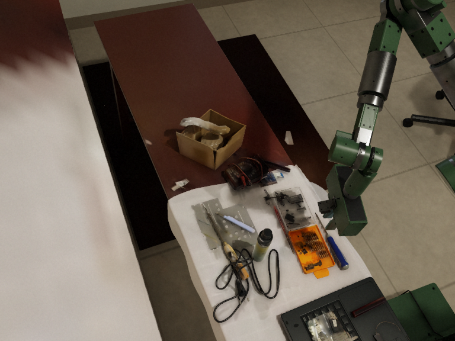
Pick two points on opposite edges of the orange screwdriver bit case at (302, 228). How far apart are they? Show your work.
True span ≈ 27.2 cm
Endpoints: (285, 189), (323, 277)
Apparent span = sqrt((323 - 285)^2 + (277 - 189)^2) = 96 px
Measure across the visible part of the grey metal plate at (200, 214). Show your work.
True span ≈ 15.6 cm
Endpoints: (214, 198), (235, 247)
Apparent span = sqrt((235 - 214)^2 + (247 - 198)^2) = 53 px
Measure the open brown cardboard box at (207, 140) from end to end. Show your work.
True span ≈ 15.7 cm
Endpoints: (197, 162), (220, 114)
Apparent span = sqrt((220 - 197)^2 + (162 - 114)^2) = 53 px
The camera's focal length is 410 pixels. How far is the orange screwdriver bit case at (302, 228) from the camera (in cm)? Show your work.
Depth = focal length * true span / apparent span = 410 * 27.2 / 96 = 116.2 cm
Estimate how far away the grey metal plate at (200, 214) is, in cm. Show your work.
Depth = focal length * true span / apparent span = 410 * 15.6 / 53 = 120.7 cm
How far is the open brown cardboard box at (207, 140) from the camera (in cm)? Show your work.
Depth = focal length * true span / apparent span = 410 * 15.7 / 53 = 121.5 cm
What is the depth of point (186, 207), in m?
1.160
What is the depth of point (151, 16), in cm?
159.0
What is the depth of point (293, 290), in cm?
106.2
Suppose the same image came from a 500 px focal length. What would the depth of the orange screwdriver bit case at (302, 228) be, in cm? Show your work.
Depth = focal length * true span / apparent span = 500 * 27.2 / 96 = 141.7 cm
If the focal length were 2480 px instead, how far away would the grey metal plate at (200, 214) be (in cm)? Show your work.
Depth = focal length * true span / apparent span = 2480 * 15.6 / 53 = 730.0 cm
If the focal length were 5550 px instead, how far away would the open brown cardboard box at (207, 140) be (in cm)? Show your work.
Depth = focal length * true span / apparent span = 5550 * 15.7 / 53 = 1644.1 cm
